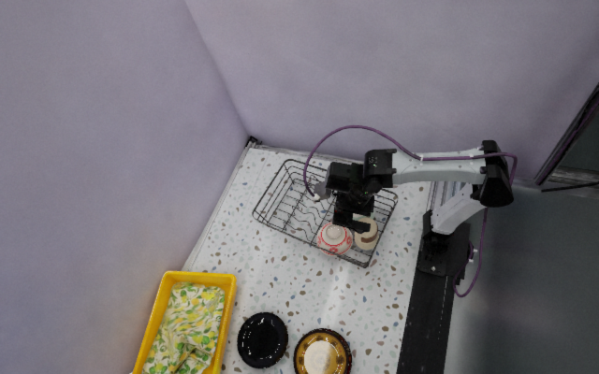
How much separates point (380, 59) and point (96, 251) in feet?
2.852

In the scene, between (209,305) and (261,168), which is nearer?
(209,305)

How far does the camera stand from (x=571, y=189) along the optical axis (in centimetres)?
110.2

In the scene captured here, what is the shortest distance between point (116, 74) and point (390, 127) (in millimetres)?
796

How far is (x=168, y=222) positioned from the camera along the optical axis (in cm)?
109.8

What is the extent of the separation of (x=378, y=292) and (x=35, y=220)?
0.869 meters

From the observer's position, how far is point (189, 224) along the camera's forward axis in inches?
47.38

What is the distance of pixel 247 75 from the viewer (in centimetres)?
116.0

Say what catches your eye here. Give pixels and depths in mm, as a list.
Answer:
- lemon patterned cloth [184,326]: 1023 mm
- wire dish rack [353,261]: 1000 mm
- black plate [263,338]: 1037 mm
- yellow plastic tray [225,279]: 1111 mm

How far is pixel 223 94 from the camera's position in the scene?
48.94 inches

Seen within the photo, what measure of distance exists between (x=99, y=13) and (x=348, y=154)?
2.930ft

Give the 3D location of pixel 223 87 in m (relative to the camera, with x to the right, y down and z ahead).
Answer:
(-0.264, -0.346, 1.235)

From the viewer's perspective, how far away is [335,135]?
1281 millimetres

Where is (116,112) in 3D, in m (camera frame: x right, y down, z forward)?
(-0.433, -0.176, 0.842)

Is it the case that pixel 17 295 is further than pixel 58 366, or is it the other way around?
pixel 58 366

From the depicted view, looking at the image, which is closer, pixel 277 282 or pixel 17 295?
pixel 17 295

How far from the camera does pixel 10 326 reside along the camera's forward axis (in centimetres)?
70.4

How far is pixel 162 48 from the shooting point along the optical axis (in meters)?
0.939
